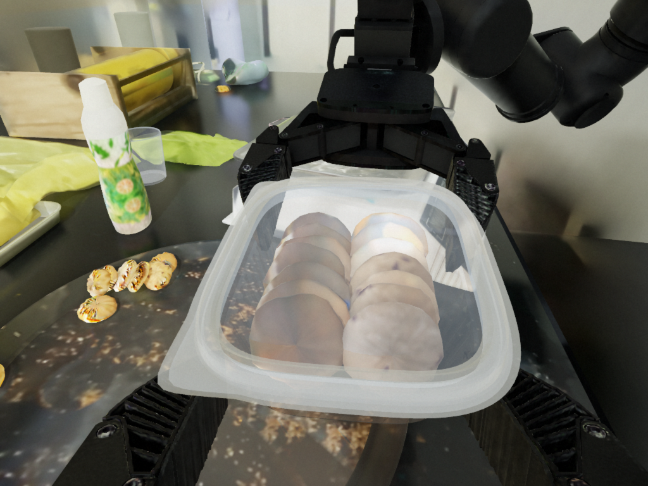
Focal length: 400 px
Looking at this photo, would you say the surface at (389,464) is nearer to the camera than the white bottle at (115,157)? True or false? True.
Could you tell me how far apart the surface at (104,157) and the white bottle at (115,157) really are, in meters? 0.013 meters.
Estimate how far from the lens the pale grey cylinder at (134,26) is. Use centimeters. 135.0 centimeters.
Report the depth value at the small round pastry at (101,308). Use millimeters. 431 millimeters.
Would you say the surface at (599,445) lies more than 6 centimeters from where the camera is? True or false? True.
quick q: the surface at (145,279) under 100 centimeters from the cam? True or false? True.
